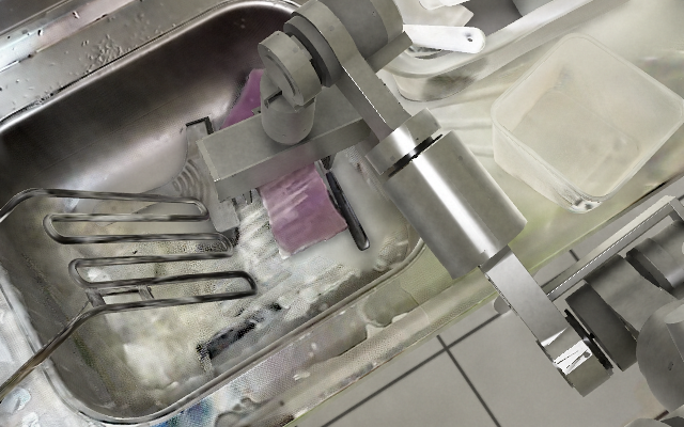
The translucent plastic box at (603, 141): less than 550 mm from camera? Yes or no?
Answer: No
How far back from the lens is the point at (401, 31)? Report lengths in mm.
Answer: 692
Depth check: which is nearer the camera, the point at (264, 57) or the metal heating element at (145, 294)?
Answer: point at (264, 57)
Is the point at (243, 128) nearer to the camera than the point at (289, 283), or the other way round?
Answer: point at (243, 128)
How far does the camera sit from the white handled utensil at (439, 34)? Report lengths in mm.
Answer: 814
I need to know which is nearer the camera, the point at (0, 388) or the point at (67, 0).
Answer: point at (0, 388)
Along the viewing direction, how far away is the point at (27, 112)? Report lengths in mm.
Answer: 915
